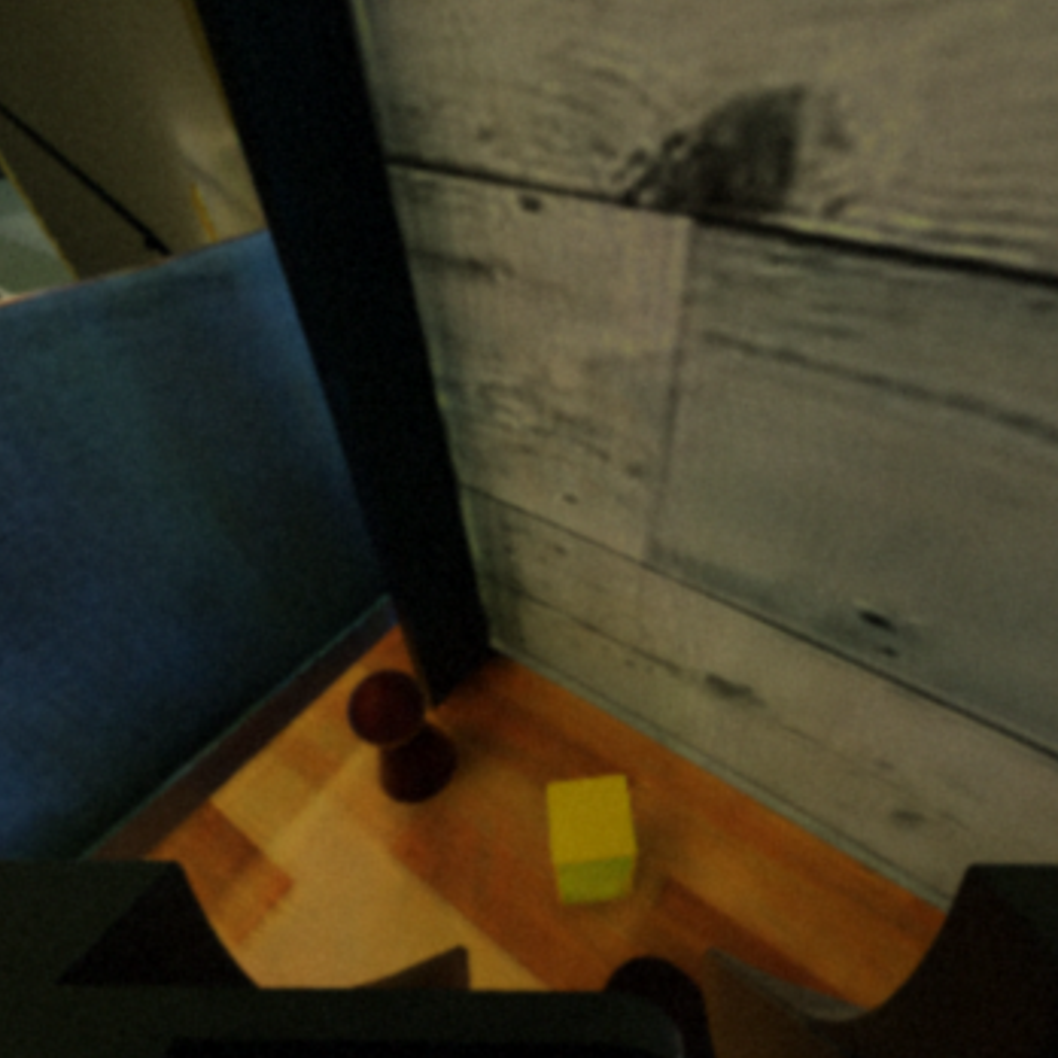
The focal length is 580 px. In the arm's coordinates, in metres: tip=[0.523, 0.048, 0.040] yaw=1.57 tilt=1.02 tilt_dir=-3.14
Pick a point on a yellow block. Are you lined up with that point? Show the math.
Yellow block: at (588, 840)
Going straight down, the gripper lands at: (588, 1009)
Offset right in the picture ≈ 0.001 m
Offset up in the picture ≈ 0.041 m
Picture right, in the arm's axes = (cos(yaw), sin(yaw)) = (cos(1.57), sin(1.57)) = (0.001, 1.000)
Picture up, in the arm's axes = (-sin(yaw), cos(yaw)) = (-1.000, 0.001)
Move = offset right × picture right + offset up × picture up = 0.001 × (0.001, 1.000) + 0.041 × (-1.000, 0.001) = (-0.041, 0.001) m
Target = tip + move = (0.523, 0.048) + (-0.041, 0.001) = (0.482, 0.049) m
Distance to move = √((-0.041)² + 0.001²) = 0.041 m
Lined up (within 0.02 m)? 0.041 ≥ 0.02, so no
